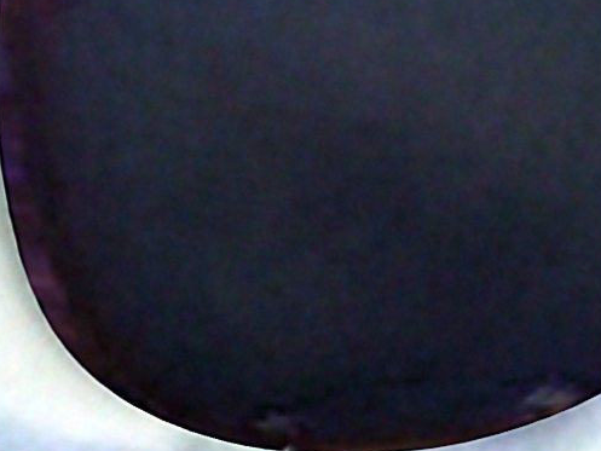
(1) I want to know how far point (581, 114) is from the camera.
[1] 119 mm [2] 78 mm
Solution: 1
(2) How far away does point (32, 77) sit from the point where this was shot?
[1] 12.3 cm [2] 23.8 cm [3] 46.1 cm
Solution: 1
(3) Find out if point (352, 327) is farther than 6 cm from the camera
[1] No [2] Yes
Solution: 2
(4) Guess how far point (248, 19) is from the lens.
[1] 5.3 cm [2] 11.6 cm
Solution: 2
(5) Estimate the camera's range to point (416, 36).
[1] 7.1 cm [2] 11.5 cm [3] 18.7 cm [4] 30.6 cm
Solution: 2
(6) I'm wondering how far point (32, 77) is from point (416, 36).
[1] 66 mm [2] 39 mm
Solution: 2
